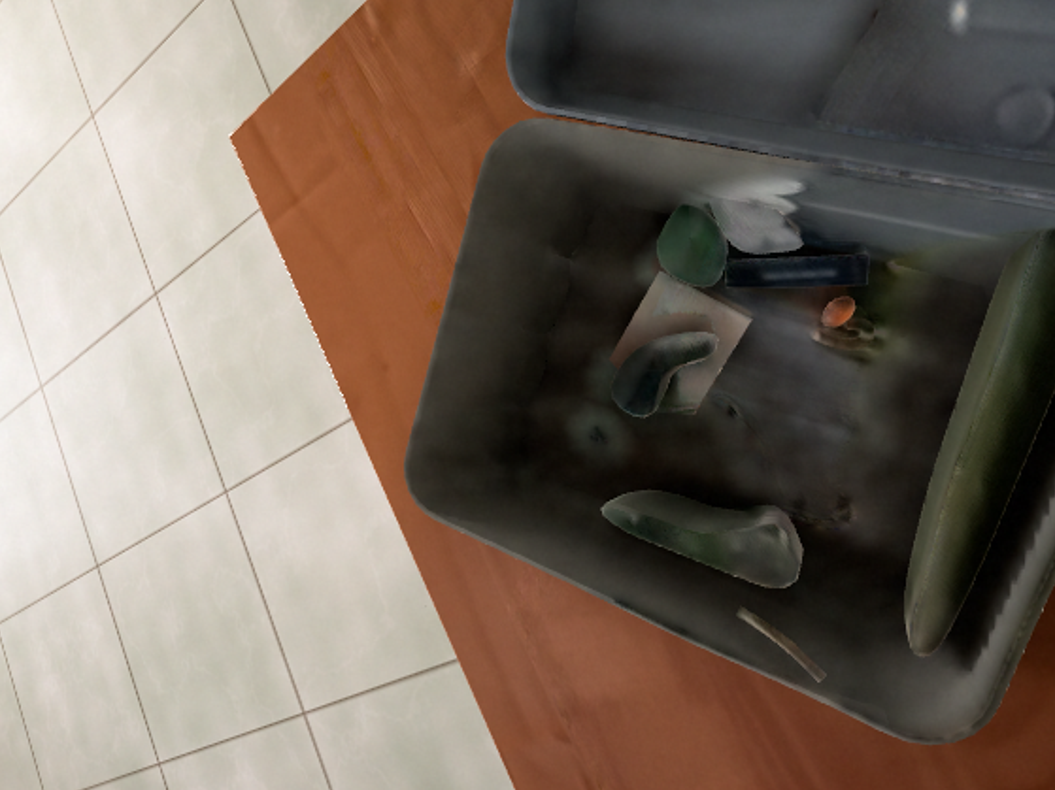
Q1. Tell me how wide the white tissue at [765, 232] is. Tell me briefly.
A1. Looks like 1.5 cm.

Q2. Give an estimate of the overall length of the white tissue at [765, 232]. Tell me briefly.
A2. It measures roughly 2.7 cm.

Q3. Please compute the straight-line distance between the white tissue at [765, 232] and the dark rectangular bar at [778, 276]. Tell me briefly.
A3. It's about 1.5 cm.

